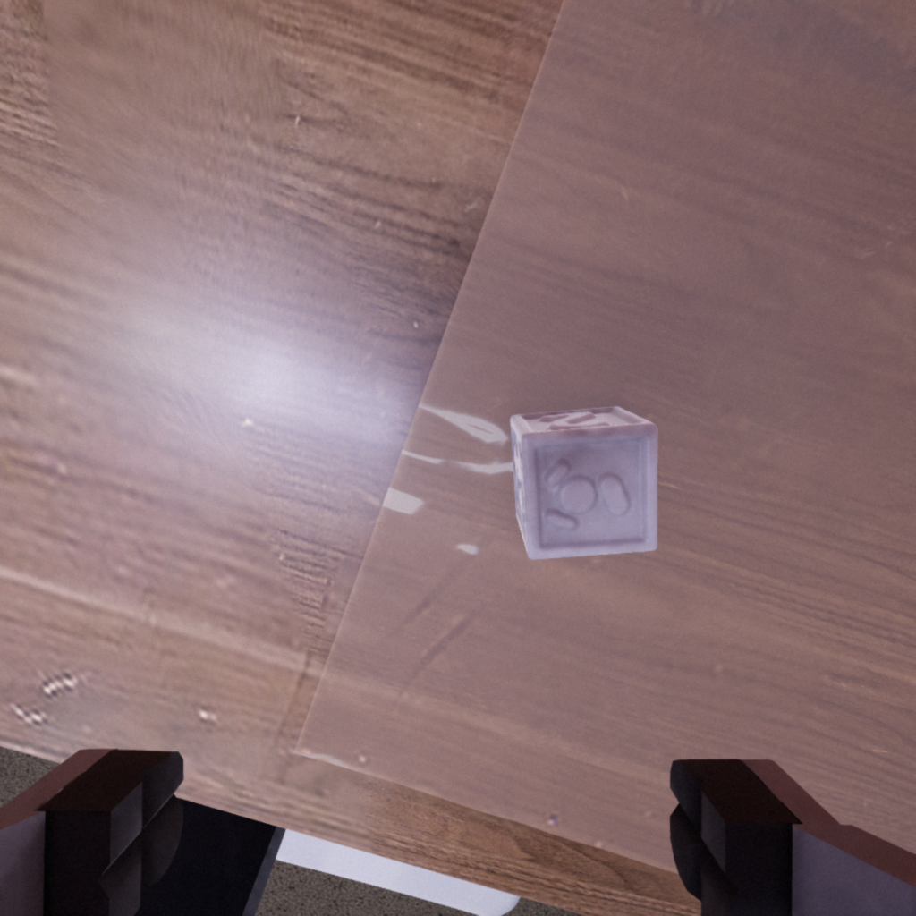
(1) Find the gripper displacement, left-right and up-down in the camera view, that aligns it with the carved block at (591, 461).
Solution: Right 5.6 centimetres, up 5.5 centimetres.
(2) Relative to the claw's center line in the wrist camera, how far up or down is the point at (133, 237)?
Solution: Up 15.6 centimetres.
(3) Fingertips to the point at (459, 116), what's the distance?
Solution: 24.4 centimetres.
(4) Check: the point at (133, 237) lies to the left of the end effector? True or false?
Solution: True.
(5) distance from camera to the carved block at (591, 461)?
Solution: 20.2 centimetres.
